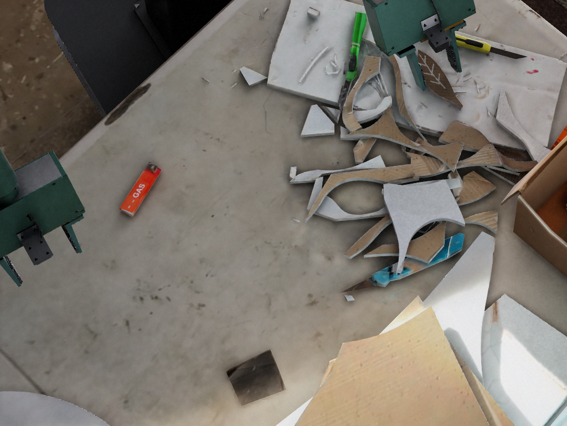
**How far do you reckon the point at (549,131) is from the orange lighter near (135,196)? (Unit: m) Round it. Reply in plain English.**
About 0.6 m apart.

**Let me know the depth of the black square scrap near (265,373). (Unit: m) Round it. Reply in plain English.**
2.0 m from the camera.

**How far do you reckon the blue craft knife near (386,277) is from the black square scrap near (265,373)? (Unit: m) Round it. Reply in plain English.**
I'd say 0.2 m.

